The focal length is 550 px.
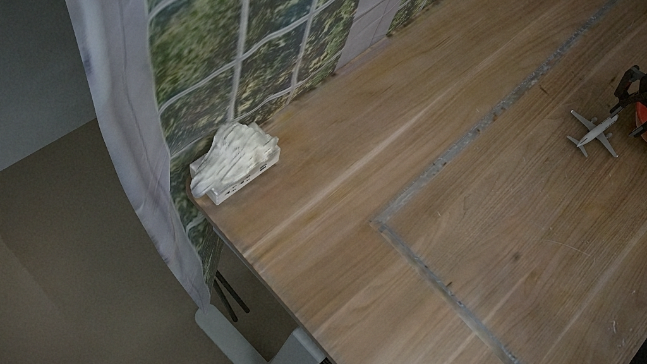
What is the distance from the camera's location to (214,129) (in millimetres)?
907

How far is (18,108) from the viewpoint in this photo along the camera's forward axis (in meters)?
1.611

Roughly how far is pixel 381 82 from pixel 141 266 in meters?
1.037

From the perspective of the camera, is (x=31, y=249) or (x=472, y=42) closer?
(x=472, y=42)

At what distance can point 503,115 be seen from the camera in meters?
1.113

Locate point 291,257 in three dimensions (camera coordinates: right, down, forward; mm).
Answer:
(-53, 125, 909)

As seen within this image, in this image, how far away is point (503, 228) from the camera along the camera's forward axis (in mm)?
1003

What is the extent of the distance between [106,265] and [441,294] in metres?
1.169

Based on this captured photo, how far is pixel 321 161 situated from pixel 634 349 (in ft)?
2.067

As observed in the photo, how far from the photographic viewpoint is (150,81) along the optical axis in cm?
59.8

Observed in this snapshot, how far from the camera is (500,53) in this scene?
3.885 ft

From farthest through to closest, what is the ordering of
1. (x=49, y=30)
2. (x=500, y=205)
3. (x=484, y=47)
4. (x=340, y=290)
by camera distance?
(x=49, y=30) > (x=484, y=47) > (x=500, y=205) > (x=340, y=290)

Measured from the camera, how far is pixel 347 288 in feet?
2.964

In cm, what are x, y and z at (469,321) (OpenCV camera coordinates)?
(24.4, 23.2, 91.6)

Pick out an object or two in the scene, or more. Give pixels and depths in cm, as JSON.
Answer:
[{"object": "white tissue box", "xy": [268, 162], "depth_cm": 94.0}, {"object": "white toy airplane", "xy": [590, 136], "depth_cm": 109.9}, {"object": "crumpled tissue", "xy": [223, 159], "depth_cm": 89.7}]

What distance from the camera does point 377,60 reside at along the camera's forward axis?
43.97 inches

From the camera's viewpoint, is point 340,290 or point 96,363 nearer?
point 340,290

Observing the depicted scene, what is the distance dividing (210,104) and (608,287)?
764 millimetres
